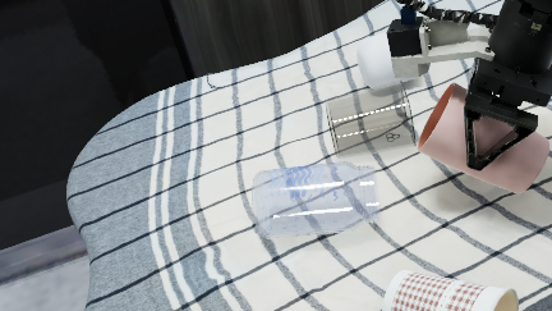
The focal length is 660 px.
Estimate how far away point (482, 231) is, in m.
0.65
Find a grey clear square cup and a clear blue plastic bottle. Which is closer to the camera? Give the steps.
Grey clear square cup: pixel (383, 131), depth ≈ 73.7 cm
Clear blue plastic bottle: pixel (332, 186), depth ≈ 63.8 cm
Depths: 63.8 < 73.7
Answer: clear blue plastic bottle
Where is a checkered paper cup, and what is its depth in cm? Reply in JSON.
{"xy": [415, 305], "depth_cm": 53.3}
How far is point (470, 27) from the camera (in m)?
0.93
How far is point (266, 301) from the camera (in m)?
0.63
